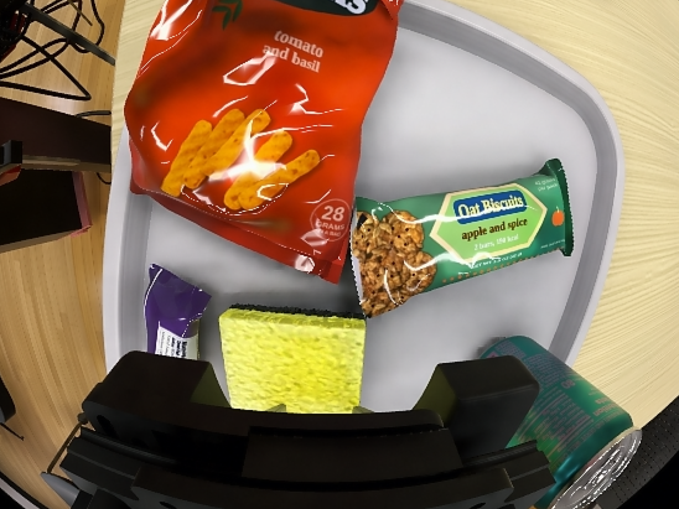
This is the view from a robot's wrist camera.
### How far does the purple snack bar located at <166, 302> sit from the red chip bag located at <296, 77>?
11.7 cm.

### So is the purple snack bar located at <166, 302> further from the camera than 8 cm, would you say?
Yes.

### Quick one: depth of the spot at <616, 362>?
18.9 cm.

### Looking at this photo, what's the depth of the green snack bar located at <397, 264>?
13.0 cm.

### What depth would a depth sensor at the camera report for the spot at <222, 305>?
15.0 cm.

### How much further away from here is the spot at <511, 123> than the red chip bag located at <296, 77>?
5.1 cm.

